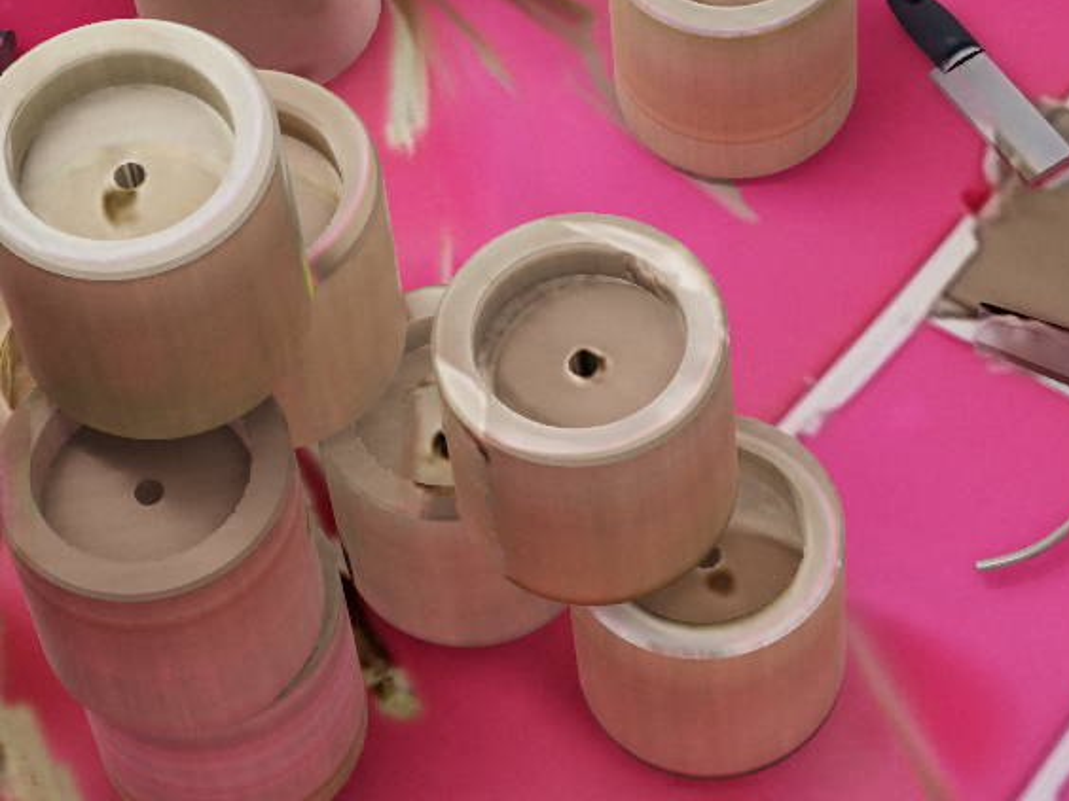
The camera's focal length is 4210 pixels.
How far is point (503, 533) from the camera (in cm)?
181.0
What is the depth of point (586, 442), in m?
1.741
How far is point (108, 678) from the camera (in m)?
1.777
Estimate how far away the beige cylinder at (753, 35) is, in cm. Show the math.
True span ≈ 12.0 cm
Opposite edges: (612, 35), (856, 35)
Apparent span = 856 - 612 = 244 px
Distance from the camera = focal length * true span / apparent span = 4210 * 12.0 / 244 = 207.0 cm
